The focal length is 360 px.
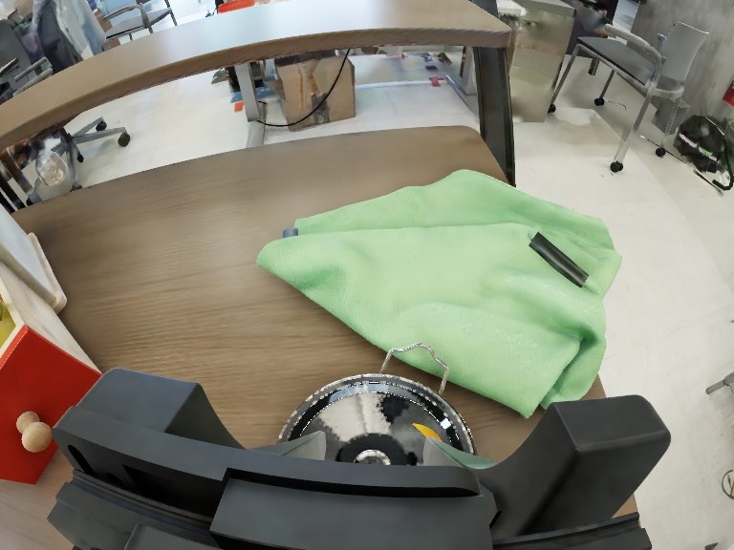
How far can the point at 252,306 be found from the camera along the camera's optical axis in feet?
0.810

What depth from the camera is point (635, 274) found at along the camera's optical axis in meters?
1.095

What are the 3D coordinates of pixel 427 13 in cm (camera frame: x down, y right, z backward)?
(-22.3, 5.2, -25.2)

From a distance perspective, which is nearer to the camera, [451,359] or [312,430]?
[312,430]

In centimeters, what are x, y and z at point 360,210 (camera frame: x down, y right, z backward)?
(-5.2, -0.5, -29.0)

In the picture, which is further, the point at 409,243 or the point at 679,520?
the point at 679,520

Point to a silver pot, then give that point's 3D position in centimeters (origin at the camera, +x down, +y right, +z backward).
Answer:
(433, 352), at (4.3, 3.7, -19.8)

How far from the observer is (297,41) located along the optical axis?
0.224 meters

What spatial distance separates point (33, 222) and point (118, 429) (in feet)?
1.568

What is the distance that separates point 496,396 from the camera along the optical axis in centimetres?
19.5

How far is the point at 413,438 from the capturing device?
16.3 cm

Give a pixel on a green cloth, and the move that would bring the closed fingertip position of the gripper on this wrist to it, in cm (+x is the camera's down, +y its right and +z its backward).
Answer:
[523, 324], offset (-4.2, 9.7, -6.9)

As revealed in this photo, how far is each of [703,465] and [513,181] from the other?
122.6 centimetres

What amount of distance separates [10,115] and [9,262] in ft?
0.664

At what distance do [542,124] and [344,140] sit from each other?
66.19 inches

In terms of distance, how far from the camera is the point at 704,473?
0.673 m

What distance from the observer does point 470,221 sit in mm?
276

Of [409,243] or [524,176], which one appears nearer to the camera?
[409,243]

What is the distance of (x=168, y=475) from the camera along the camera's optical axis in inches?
1.36
